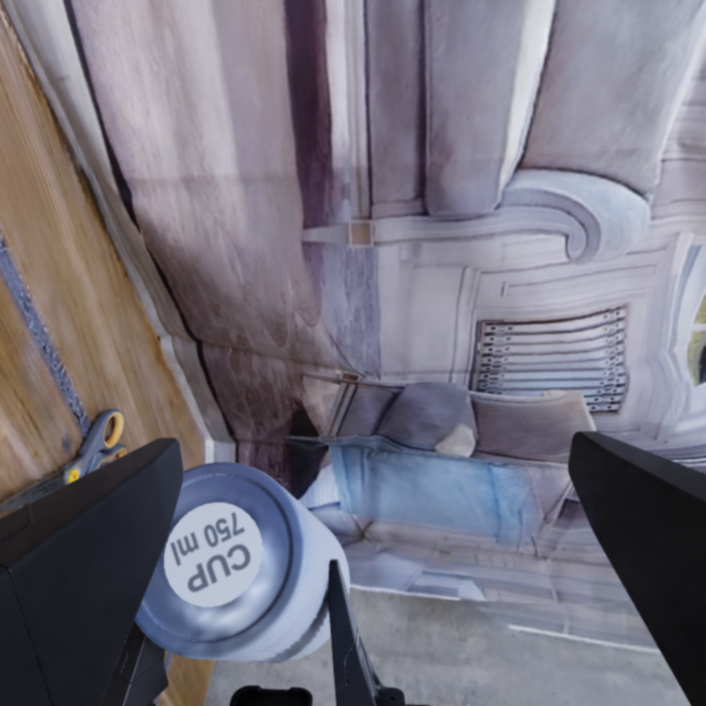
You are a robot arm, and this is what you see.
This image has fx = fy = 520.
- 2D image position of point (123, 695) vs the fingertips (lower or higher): lower
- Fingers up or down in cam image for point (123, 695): down
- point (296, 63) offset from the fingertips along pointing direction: 41 centimetres
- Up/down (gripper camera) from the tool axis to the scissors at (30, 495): down
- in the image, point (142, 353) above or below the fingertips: above
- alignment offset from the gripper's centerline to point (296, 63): 4 centimetres to the left and 14 centimetres up
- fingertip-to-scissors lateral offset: 26 centimetres to the left
